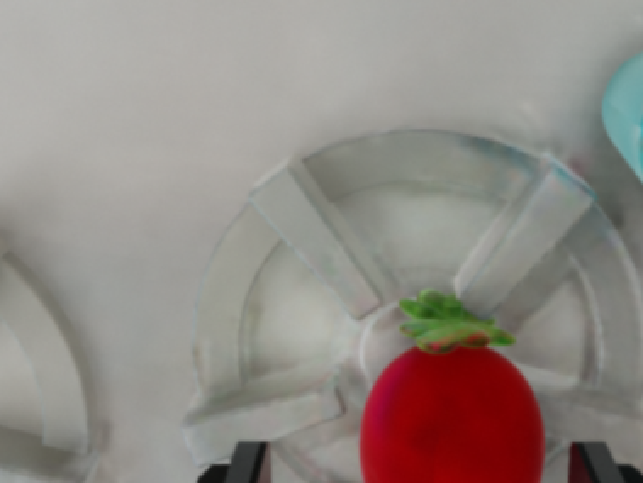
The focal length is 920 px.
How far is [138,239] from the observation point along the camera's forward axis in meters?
0.269

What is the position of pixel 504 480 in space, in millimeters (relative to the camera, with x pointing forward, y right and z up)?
(215, 43, -56)

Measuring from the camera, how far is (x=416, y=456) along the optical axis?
0.216 meters

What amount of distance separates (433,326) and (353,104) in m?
0.066

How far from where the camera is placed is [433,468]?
8.44 inches

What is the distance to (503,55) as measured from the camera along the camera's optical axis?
9.66 inches

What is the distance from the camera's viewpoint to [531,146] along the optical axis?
252 mm

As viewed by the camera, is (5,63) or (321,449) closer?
(5,63)

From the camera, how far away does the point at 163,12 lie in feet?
0.820

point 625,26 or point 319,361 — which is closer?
point 625,26

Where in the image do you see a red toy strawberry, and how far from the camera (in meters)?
(448, 477), 0.214 meters

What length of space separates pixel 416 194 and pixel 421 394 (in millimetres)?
63

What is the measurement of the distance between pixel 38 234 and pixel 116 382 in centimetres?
5.0

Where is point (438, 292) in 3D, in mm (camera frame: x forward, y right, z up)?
(253, 32, -14)

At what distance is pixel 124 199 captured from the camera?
0.266 m

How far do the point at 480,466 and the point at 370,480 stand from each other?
0.097ft

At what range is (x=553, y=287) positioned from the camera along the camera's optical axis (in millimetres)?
262

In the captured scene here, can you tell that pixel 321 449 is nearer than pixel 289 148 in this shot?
No
